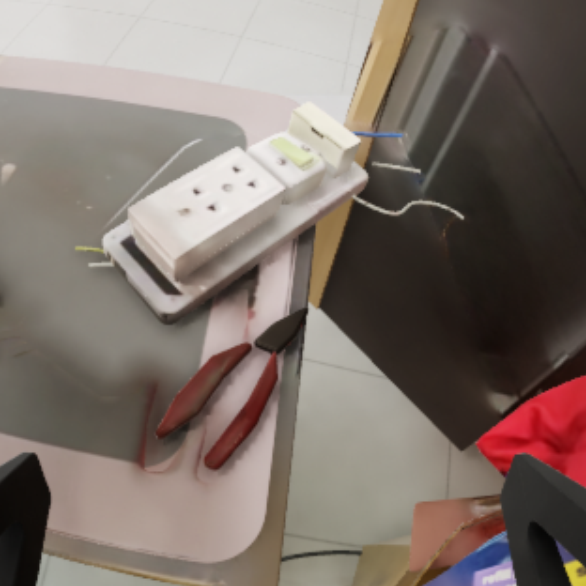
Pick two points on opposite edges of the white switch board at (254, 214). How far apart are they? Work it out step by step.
Actual size ≈ 7.8 cm
Edge pixels: (214, 157), (279, 249)
Size in the image = √((279 − 214)² + (249 − 157)²) = 113 px
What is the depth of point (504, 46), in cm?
48.3
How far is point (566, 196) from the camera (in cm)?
52.7
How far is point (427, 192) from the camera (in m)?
0.673
